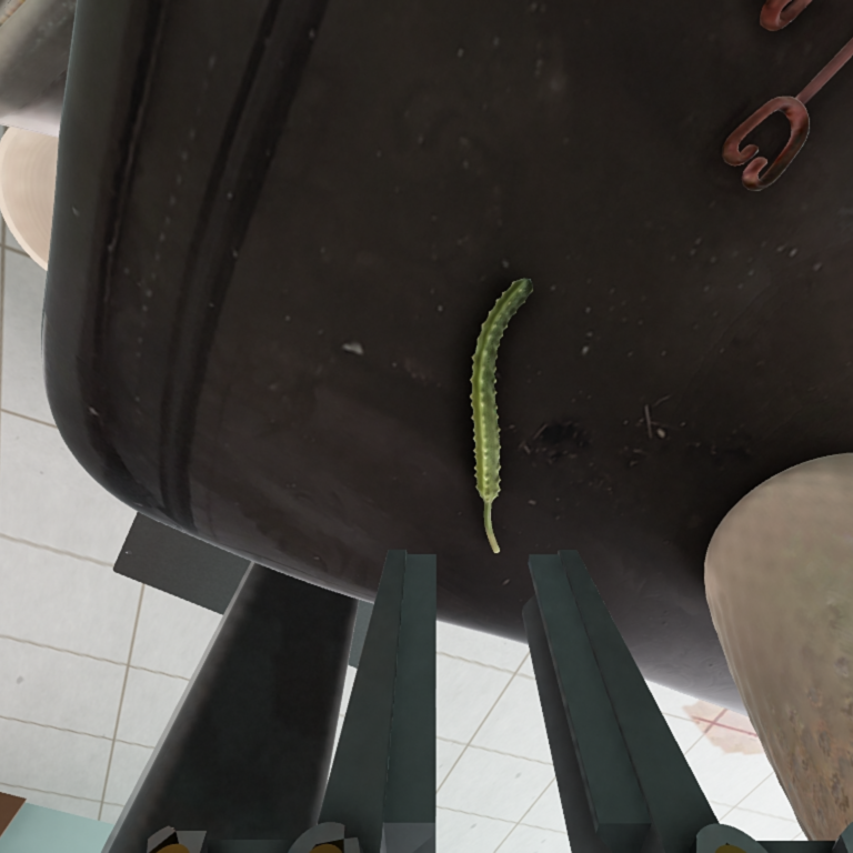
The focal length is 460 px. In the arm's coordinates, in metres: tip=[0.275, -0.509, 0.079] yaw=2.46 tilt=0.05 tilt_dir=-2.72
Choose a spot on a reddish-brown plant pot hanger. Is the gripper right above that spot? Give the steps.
Reddish-brown plant pot hanger: pixel (794, 113)
Spot straight below the gripper: (459, 448)
Offset right in the image ~ 0.098 m
Offset up in the image ~ 0.117 m
Image right, in the arm's axes = (cos(yaw), sin(yaw)) = (cos(2.46), sin(2.46)) = (-0.777, 0.630)
Image up, in the arm's axes = (-sin(yaw), cos(yaw)) = (-0.630, -0.777)
Move = offset right * image right + offset up * image up = 0.098 * (-0.777, 0.630) + 0.117 * (-0.630, -0.777) = (-0.150, -0.029) m
New position = tip + move = (0.275, -0.509) + (-0.150, -0.029) = (0.125, -0.538) m
Length of the move = sqrt((-0.150)**2 + (-0.029)**2) = 0.153 m
Lined up (within 0.02 m)? 0.153 >= 0.02, so no
